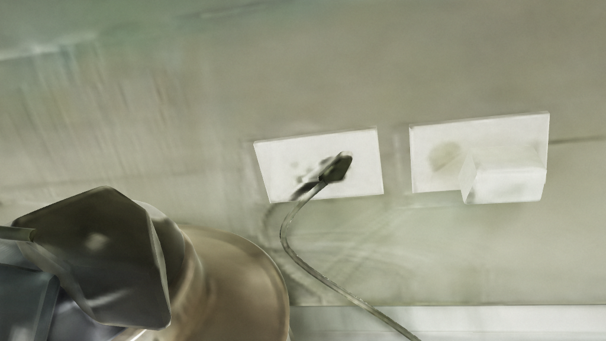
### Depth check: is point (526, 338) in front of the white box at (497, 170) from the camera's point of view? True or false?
False

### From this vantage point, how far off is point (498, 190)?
424 millimeters

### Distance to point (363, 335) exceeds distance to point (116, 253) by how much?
260 millimeters

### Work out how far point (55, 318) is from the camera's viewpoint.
317 millimeters

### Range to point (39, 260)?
331 millimeters

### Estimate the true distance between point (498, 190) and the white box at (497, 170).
19 millimeters

